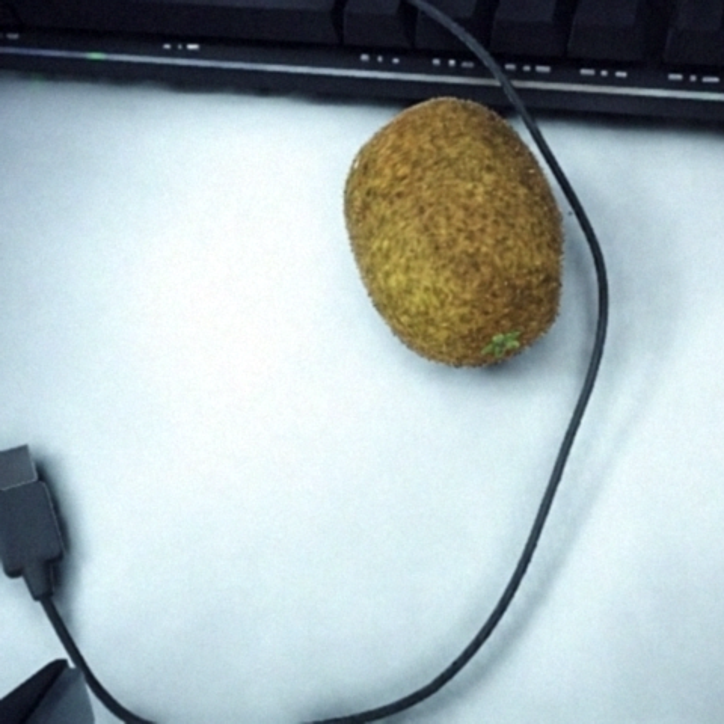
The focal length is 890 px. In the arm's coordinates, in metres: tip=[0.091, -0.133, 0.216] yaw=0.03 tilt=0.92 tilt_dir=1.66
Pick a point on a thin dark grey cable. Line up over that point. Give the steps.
Thin dark grey cable: pixel (400, 703)
Where the gripper would land: below the picture
Offset right in the picture ≈ -0.031 m
Offset up in the picture ≈ 0.012 m
Picture right, in the arm's axes = (cos(yaw), sin(yaw)) = (cos(0.03), sin(0.03)) = (1.000, 0.030)
Picture up, in the arm's axes = (-sin(yaw), cos(yaw)) = (-0.030, 1.000)
Move = offset right × picture right + offset up × picture up = -0.031 × (1.000, 0.030) + 0.012 × (-0.030, 1.000) = (-0.031, 0.011) m
Goal = tip + move = (0.091, -0.133) + (-0.031, 0.011) = (0.060, -0.122) m
Length of the move = √((-0.031)² + 0.011²) = 0.033 m
Lined up already (within 0.02 m)? 0.033 ≥ 0.02, so no
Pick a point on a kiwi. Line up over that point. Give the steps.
Kiwi: pixel (415, 240)
Where the gripper would land: below the picture
Offset right in the picture ≈ -0.023 m
Offset up in the picture ≈ 0.111 m
Picture right, in the arm's axes = (cos(yaw), sin(yaw)) = (cos(0.03), sin(0.03)) = (1.000, 0.030)
Picture up, in the arm's axes = (-sin(yaw), cos(yaw)) = (-0.030, 1.000)
Move = offset right × picture right + offset up × picture up = -0.023 × (1.000, 0.030) + 0.111 × (-0.030, 1.000) = (-0.026, 0.110) m
Goal = tip + move = (0.091, -0.133) + (-0.026, 0.110) = (0.065, -0.023) m
Length of the move = √((-0.026)² + 0.110²) = 0.113 m
Lined up already (within 0.02 m)? 0.113 ≥ 0.02, so no
